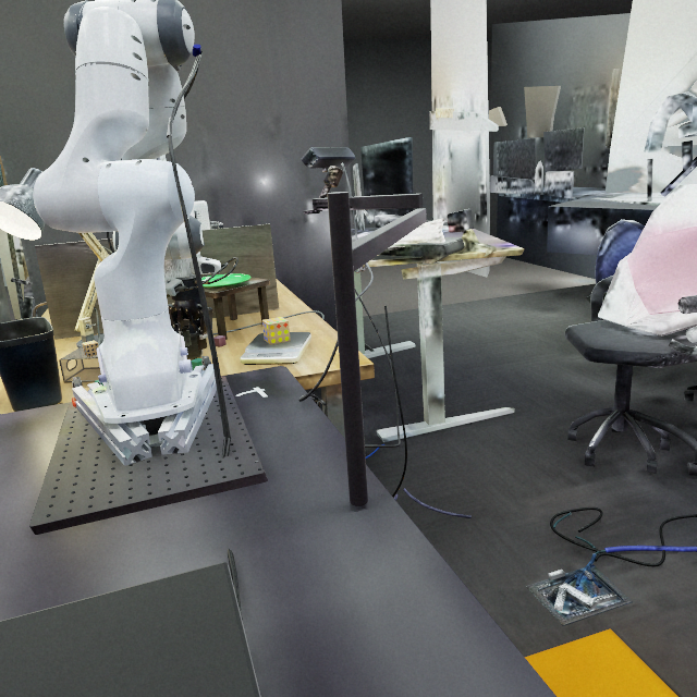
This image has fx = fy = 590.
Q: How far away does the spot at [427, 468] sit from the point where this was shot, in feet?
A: The spot at [427, 468] sits about 7.7 ft away.
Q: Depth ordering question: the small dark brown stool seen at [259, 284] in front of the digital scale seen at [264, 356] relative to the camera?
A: no
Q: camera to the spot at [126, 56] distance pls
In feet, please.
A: The depth is 3.0 ft.
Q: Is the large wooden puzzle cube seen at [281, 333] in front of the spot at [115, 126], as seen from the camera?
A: no
